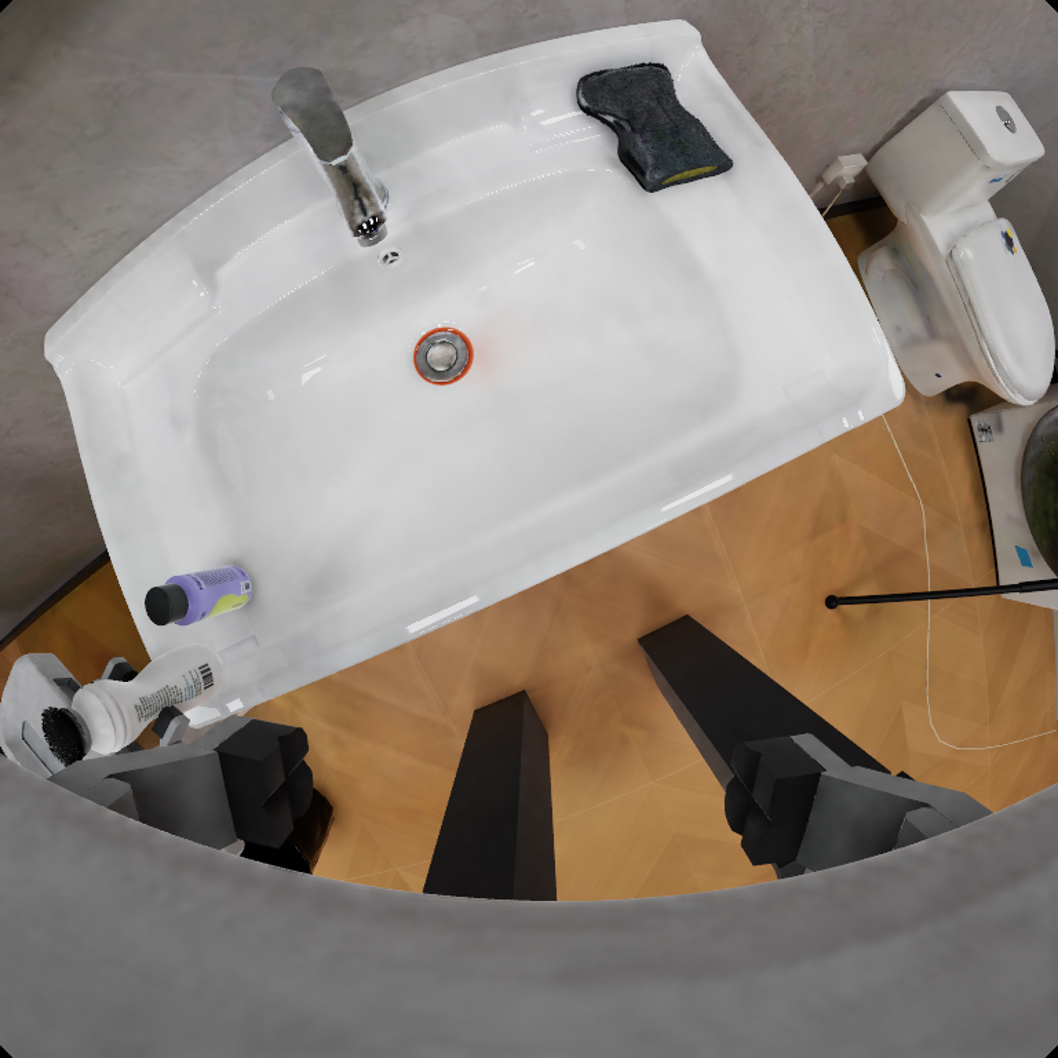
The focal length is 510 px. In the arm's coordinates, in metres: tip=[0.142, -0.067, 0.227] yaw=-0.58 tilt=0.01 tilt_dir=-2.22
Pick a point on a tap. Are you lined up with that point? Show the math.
Tap: pixel (298, 97)
Going straight down, the gripper lands at: (531, 561)
Error right in the picture ≈ -0.162 m
Error up in the picture ≈ 0.320 m
Picture right, in the arm's axes = (cos(yaw), sin(yaw)) = (cos(-0.58), sin(-0.58)) = (0.836, -0.548)
Picture up, in the arm's axes = (-sin(yaw), cos(yaw)) = (0.548, 0.836)
Move = error right * picture right + error up * picture up = -0.162 * (0.836, -0.548) + 0.320 * (0.548, 0.836) = (0.040, 0.356) m
Goal = tip + move = (0.142, -0.067) + (0.040, 0.356) = (0.182, 0.289) m
Length of the move = sqrt(0.040^2 + 0.356^2) = 0.358 m
Lined up (within 0.02 m)? 0.358 >= 0.02, so no
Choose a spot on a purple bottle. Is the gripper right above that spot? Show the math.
Purple bottle: pixel (208, 591)
Going straight down, the gripper lands at: (531, 561)
Error right in the picture ≈ -0.269 m
Error up in the picture ≈ -0.031 m
Picture right, in the arm's axes = (cos(yaw), sin(yaw)) = (cos(-0.58), sin(-0.58)) = (0.836, -0.548)
Picture up, in the arm's axes = (-sin(yaw), cos(yaw)) = (0.548, 0.836)
Move = error right * picture right + error up * picture up = -0.269 * (0.836, -0.548) + (-0.031) * (0.548, 0.836) = (-0.242, 0.121) m
Goal = tip + move = (0.142, -0.067) + (-0.242, 0.121) = (-0.100, 0.054) m
Length of the move = sqrt((-0.242)^2 + 0.121^2) = 0.271 m
Lined up (within 0.02 m)? 0.271 >= 0.02, so no
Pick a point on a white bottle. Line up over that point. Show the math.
White bottle: pixel (186, 689)
Going straight down, the gripper lands at: (531, 561)
Error right in the picture ≈ -0.214 m
Error up in the picture ≈ -0.072 m
Picture right, in the arm's axes = (cos(yaw), sin(yaw)) = (cos(-0.58), sin(-0.58)) = (0.836, -0.548)
Picture up, in the arm's axes = (-sin(yaw), cos(yaw)) = (0.548, 0.836)
Move = error right * picture right + error up * picture up = -0.214 * (0.836, -0.548) + (-0.072) * (0.548, 0.836) = (-0.218, 0.057) m
Goal = tip + move = (0.142, -0.067) + (-0.218, 0.057) = (-0.076, -0.010) m
Length of the move = sqrt((-0.218)^2 + 0.057^2) = 0.225 m
Lined up already (within 0.02 m)? 0.225 >= 0.02, so no
